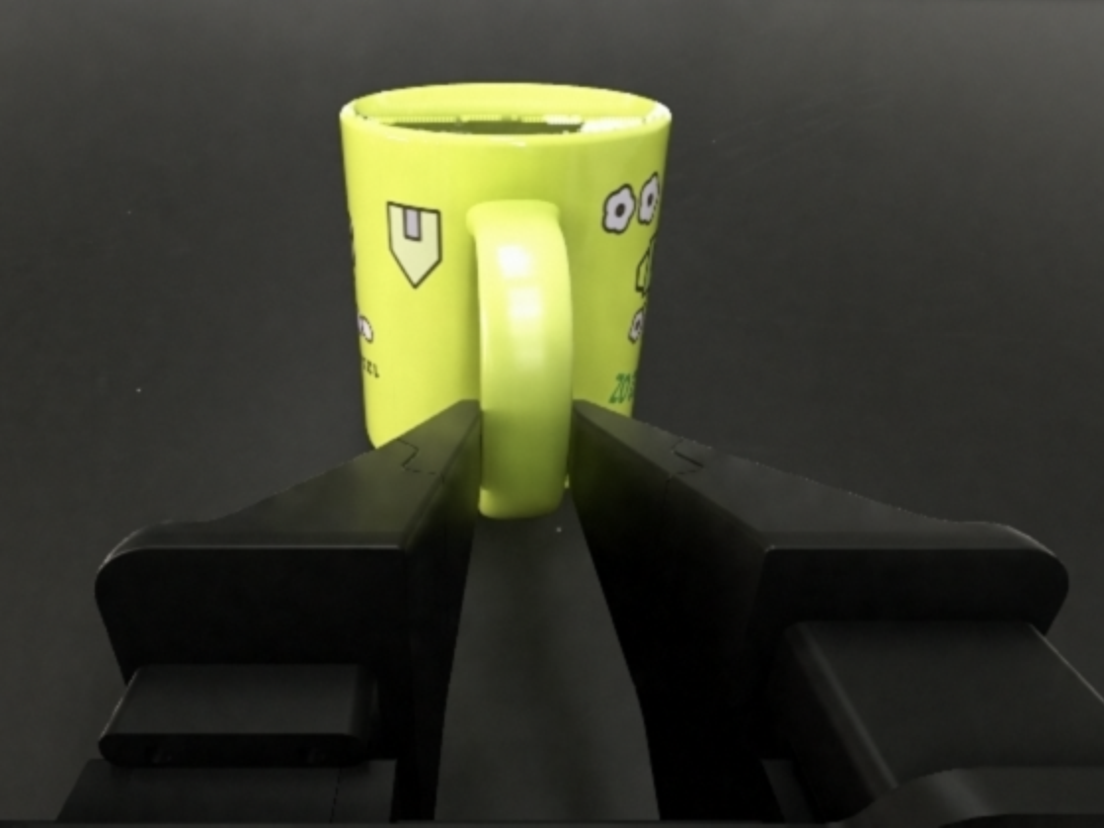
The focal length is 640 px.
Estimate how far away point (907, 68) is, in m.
0.416
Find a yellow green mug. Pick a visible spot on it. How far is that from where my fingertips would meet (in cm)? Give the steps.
Where the fingertips would meet: at (531, 415), depth ≈ 13.1 cm
Yellow green mug: at (453, 305), depth ≈ 14.7 cm
Forward = object depth − fingertip depth = 14.7 − 13.1 = 1.6 cm
Right of the fingertips ≈ -1.6 cm
Down from the fingertips ≈ -2.4 cm
Straight-line distance = √(forward² + right² + down²) = √(1.6² + (-1.6)² + (-2.4)²) = 3.3 cm
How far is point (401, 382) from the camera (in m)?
0.166
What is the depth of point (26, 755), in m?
0.156
